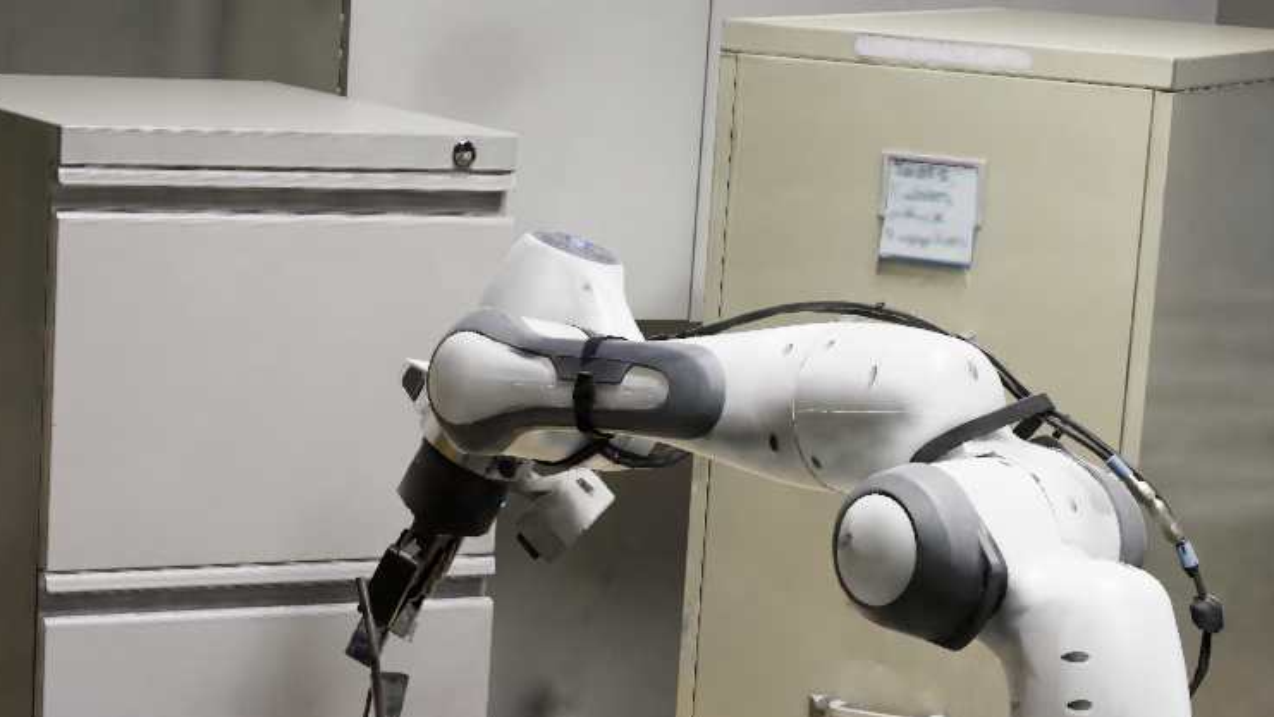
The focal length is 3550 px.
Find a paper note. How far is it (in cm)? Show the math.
Pixel: (946, 210)
Opposite edges: (923, 262), (937, 167)
Span in the image = sqrt((937 - 923)^2 + (262 - 167)^2) = 96 px
Actual span ≈ 7.7 cm
Distance from the camera = focal length * actual span / span in the image = 3550 * 7.7 / 96 = 284.7 cm
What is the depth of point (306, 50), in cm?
331.1
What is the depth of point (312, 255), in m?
2.701
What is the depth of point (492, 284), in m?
2.522
